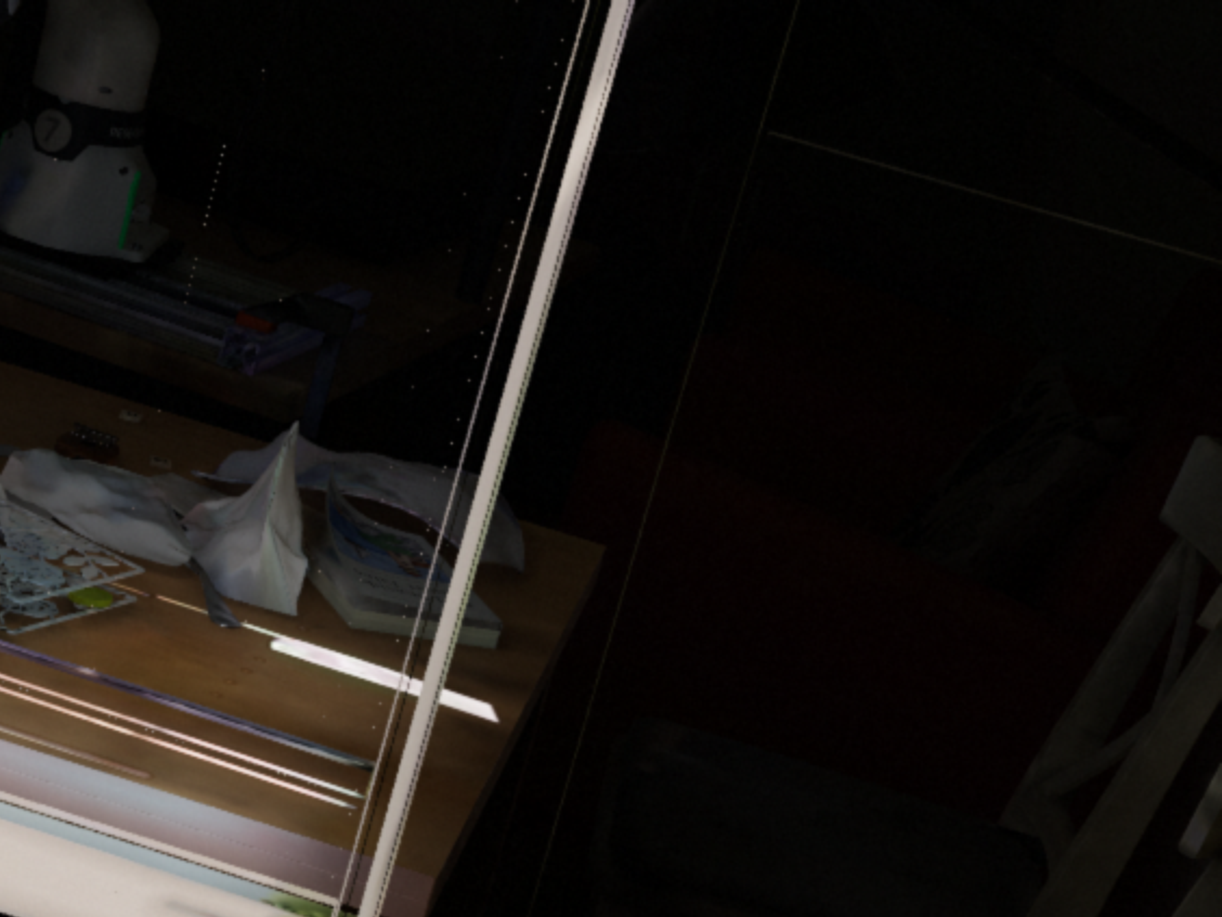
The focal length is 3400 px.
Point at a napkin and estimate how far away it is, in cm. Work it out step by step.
Pixel: (139, 504)
Edge pixels: (2, 473), (183, 530)
Apparent size = √((183 - 2)² + (530 - 473)²) = 190 px
Physical size ≈ 14.6 cm
Depth = focal length · physical size / apparent size = 3400 · 14.6 / 190 = 261.3 cm
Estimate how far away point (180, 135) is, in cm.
388.2
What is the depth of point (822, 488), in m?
4.254
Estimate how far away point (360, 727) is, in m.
2.372
